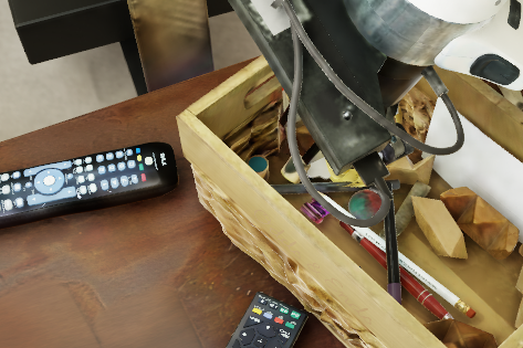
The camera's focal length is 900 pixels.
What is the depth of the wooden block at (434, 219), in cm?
75.2
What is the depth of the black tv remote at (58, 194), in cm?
76.9
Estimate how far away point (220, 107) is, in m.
0.688
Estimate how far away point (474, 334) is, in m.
0.679
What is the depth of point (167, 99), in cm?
82.9
